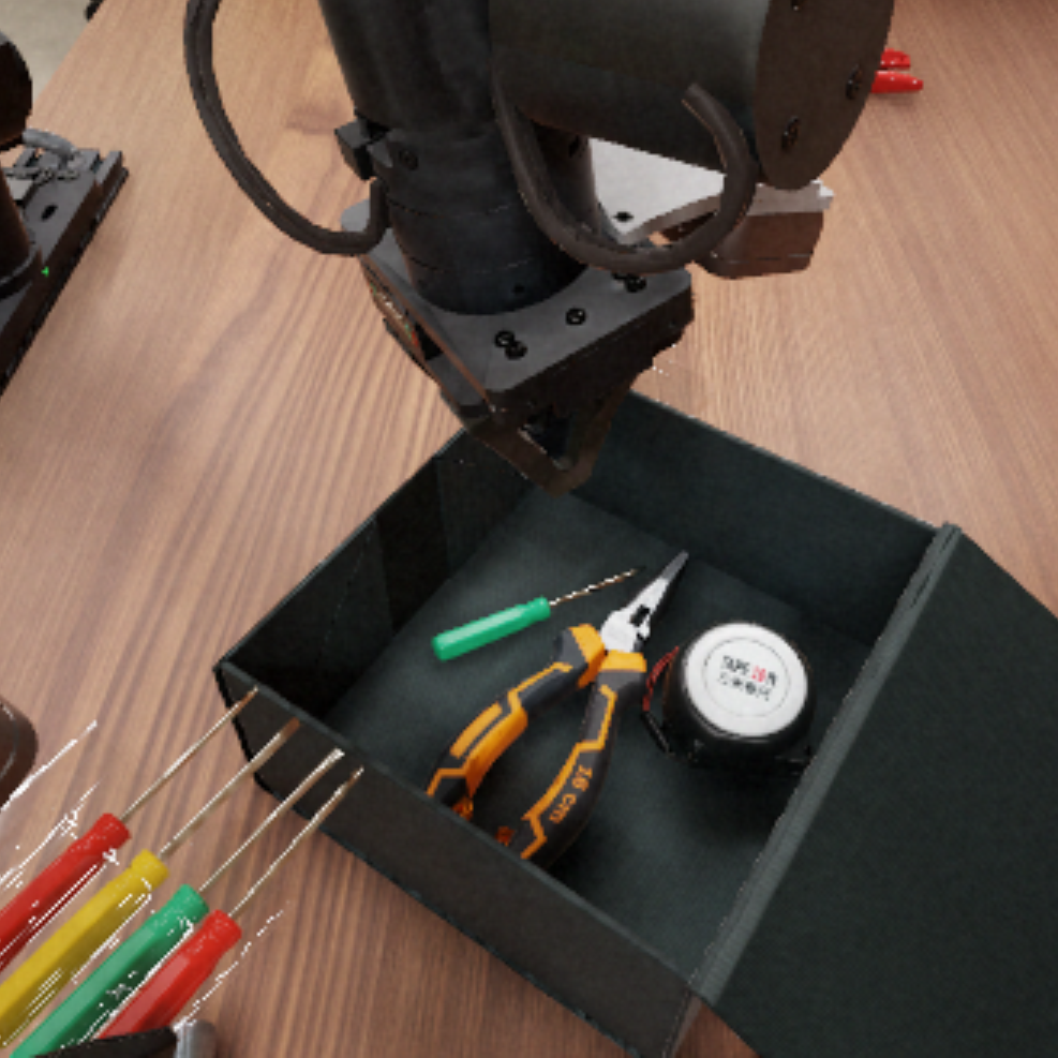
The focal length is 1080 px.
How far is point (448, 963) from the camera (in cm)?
36.5
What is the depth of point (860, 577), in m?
0.43
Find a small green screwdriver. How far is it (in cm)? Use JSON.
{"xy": [445, 651], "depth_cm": 43.8}
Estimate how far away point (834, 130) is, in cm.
21.3
